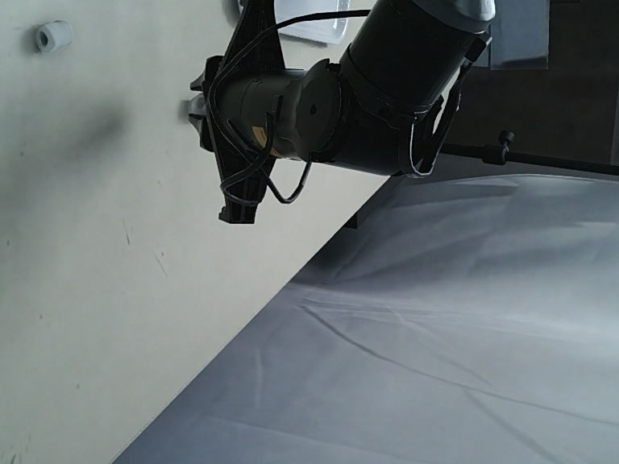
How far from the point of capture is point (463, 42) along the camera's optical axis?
1.543ft

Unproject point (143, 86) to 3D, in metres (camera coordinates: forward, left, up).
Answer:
(0.729, 0.132, 0.116)

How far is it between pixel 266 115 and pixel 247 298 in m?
0.423

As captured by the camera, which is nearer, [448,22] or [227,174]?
[448,22]

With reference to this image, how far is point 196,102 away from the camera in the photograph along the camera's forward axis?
709mm

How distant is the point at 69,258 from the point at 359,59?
29.9 cm

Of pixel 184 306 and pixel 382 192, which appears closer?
pixel 184 306

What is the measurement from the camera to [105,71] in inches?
26.87

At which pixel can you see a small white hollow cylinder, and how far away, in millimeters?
(46,39), 611 millimeters

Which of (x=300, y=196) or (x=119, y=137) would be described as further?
(x=300, y=196)

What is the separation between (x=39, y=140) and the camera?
0.628 m

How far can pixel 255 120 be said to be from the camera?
58.4cm

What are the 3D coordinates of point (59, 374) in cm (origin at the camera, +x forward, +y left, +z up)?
(68.7, 18.7, -10.7)

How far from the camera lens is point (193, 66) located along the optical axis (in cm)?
79.3

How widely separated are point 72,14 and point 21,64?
6.1cm

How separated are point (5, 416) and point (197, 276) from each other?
0.838 feet

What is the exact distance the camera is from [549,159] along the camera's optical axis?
1.559 m

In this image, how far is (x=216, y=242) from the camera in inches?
34.47
